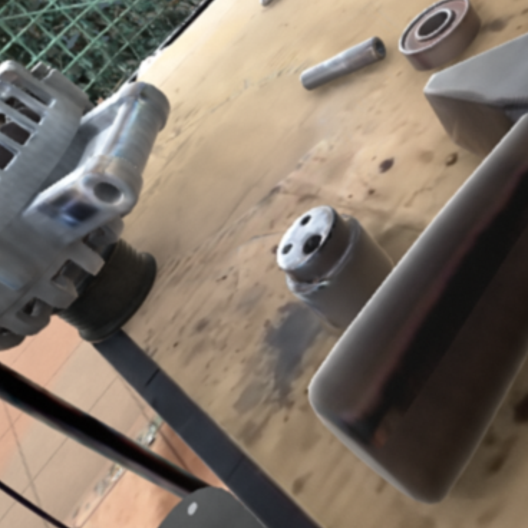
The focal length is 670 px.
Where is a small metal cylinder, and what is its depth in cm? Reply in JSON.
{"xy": [359, 55], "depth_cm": 35.6}
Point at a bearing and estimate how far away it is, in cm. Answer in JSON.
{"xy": [449, 30], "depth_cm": 30.7}
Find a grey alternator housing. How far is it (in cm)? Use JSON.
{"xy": [5, 172], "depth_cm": 27.3}
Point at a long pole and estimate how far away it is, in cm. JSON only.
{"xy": [23, 395], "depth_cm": 71.6}
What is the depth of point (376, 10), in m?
0.405
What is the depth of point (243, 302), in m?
0.296
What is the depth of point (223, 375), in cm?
27.1
